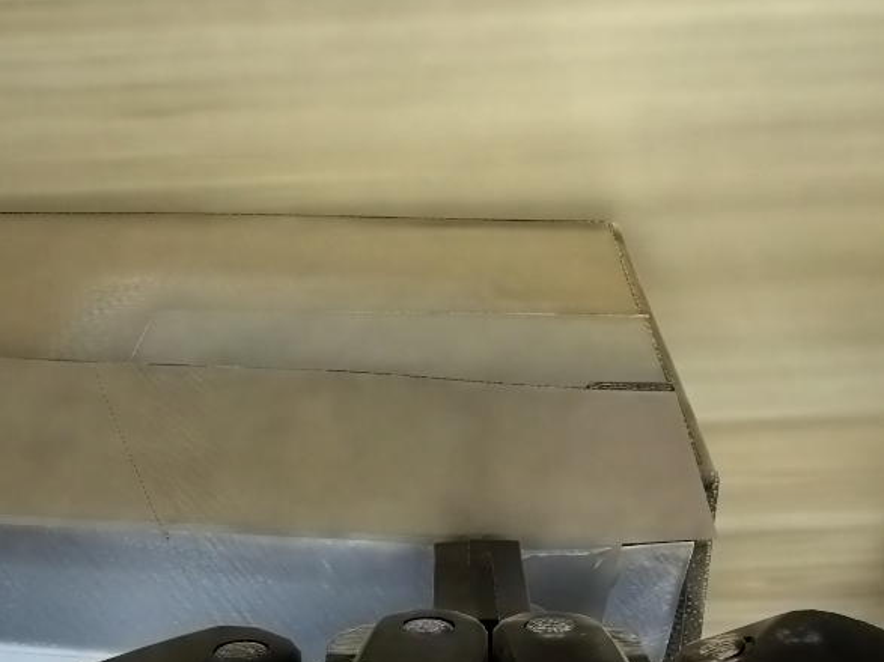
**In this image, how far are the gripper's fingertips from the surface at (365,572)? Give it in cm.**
1.8 centimetres.

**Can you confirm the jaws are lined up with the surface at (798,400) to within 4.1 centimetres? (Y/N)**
N.

